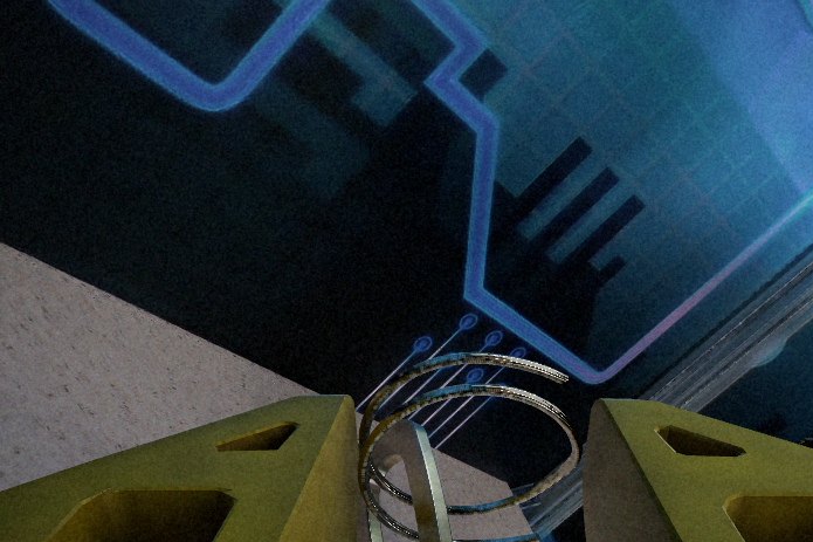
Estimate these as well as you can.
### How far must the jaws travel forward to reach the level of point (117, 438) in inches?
Depth-wise, along the approach, point (117, 438) lies in front of the fingers by 11.4 inches.

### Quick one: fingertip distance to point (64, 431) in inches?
The Euclidean distance from the gripper fingertips to point (64, 431) is 16.7 inches.

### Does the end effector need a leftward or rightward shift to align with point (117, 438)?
The side of the gripper that point (117, 438) is on is the left.

